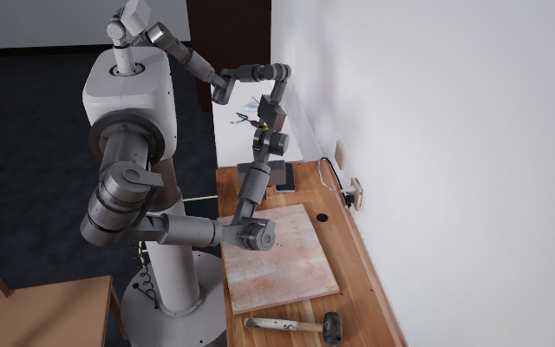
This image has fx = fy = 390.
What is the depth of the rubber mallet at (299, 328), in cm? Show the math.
Actual size ≈ 22.5 cm
Opposite edges: (261, 328), (341, 328)
Size in the image = 341 - 261 = 80 px
Distance = focal length × actual size / size in the image = 390 × 22.5 / 80 = 109.7 cm
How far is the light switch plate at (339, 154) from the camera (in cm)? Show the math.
Actual size ≈ 11.5 cm
Opposite edges: (340, 140), (340, 169)
Size in the image = 169 - 140 = 29 px
Distance = focal length × actual size / size in the image = 390 × 11.5 / 29 = 154.7 cm
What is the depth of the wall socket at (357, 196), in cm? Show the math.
Actual size ≈ 11.4 cm
Opposite edges: (355, 177), (359, 210)
Size in the image = √((359 - 355)² + (210 - 177)²) = 33 px
Distance = focal length × actual size / size in the image = 390 × 11.4 / 33 = 134.7 cm
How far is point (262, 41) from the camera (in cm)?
309.6
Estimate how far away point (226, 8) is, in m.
2.893
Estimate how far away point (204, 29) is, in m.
2.966
